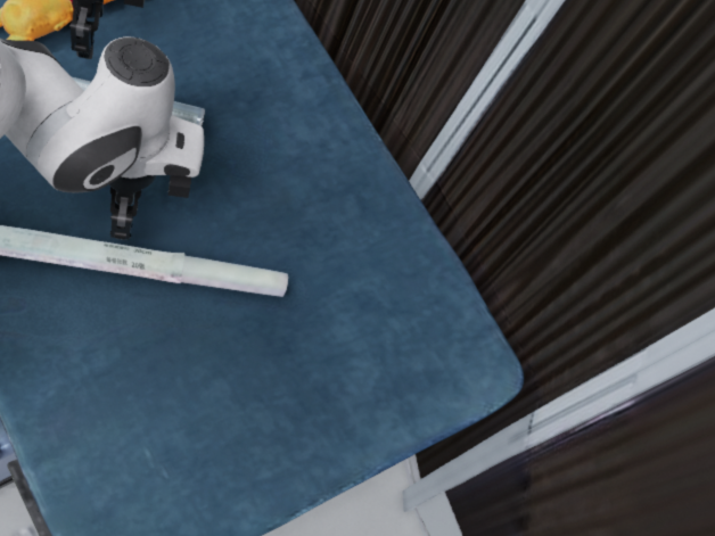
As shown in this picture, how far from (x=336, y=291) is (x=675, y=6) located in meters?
0.603

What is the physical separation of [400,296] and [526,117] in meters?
0.327

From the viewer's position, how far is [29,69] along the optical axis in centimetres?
97.7

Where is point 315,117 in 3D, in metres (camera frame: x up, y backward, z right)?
(0.244, -1.547, -0.068)

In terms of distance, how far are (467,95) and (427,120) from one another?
14.2 centimetres

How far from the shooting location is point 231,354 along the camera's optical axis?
1351 millimetres

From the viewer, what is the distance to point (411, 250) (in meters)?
1.494

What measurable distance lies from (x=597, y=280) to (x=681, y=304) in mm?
178

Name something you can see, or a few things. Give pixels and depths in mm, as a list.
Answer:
- long white tube (142, 265): 1333 mm

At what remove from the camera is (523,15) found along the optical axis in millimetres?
1398

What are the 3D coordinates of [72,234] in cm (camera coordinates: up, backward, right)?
(4.8, -136.0, -41.5)

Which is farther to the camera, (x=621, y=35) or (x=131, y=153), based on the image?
(x=621, y=35)

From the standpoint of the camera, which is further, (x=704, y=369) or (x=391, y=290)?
(x=391, y=290)

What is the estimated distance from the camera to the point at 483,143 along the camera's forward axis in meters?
1.599

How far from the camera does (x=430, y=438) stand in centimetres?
137.9

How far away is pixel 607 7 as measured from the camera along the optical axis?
123.9 cm

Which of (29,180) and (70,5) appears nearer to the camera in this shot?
(29,180)

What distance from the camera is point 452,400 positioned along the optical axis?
1412mm
